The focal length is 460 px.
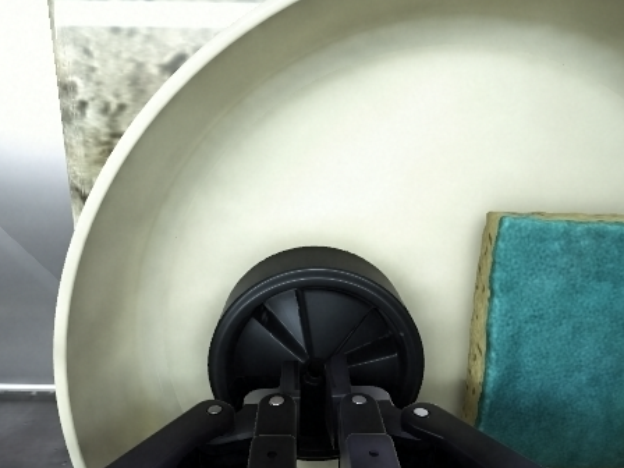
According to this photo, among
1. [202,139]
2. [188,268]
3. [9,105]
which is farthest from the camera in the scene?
[9,105]

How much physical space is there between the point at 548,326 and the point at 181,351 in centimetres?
15.6

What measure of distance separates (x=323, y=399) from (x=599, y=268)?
120 millimetres

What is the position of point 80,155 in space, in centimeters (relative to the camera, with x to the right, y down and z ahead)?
(-9.7, -3.3, 19.0)

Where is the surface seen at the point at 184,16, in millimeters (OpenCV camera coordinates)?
(-49, -84, 179)

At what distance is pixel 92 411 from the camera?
16.8 centimetres

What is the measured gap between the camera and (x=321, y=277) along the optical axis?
0.169 meters

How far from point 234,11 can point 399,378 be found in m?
0.157

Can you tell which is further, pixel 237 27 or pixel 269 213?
pixel 269 213

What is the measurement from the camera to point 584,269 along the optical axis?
0.184m

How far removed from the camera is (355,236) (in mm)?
197

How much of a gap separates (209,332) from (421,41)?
149 mm

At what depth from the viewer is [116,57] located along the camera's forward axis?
0.182 m

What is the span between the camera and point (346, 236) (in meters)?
0.197

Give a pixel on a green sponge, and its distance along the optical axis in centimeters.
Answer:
[575,401], 19.9 centimeters

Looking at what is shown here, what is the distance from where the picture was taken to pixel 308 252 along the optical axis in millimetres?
188

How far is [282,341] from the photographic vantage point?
178 millimetres
